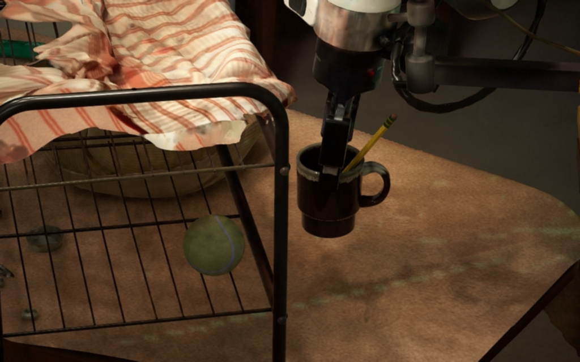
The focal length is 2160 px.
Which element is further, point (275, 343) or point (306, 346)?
point (306, 346)

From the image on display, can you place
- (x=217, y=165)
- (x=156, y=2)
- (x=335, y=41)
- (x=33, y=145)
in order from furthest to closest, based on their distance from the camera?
(x=217, y=165)
(x=156, y=2)
(x=335, y=41)
(x=33, y=145)

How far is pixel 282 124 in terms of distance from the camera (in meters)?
2.08

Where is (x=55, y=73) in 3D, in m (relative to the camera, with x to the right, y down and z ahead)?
(-0.237, -0.108, 2.184)

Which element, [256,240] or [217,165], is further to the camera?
[217,165]

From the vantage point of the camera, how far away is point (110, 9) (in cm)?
240.1

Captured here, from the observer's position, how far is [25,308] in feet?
8.03

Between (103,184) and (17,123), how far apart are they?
0.53 meters

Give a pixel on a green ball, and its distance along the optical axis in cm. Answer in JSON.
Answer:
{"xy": [220, 254], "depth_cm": 222.4}

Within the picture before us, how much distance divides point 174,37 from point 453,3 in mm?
318

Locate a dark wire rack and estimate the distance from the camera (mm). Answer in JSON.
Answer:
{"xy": [278, 156], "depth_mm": 2096}

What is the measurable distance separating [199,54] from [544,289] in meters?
0.50

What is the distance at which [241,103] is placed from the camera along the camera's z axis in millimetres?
2166

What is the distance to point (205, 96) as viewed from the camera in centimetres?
204.7

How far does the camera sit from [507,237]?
2.61 meters

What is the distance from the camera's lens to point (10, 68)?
2.19 metres

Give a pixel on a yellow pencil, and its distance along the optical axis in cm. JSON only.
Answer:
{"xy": [362, 153], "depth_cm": 237.6}

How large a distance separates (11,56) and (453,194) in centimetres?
69.3

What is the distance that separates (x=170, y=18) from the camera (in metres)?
2.40

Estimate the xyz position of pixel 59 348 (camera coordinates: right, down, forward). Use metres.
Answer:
(-0.253, 0.184, 2.378)
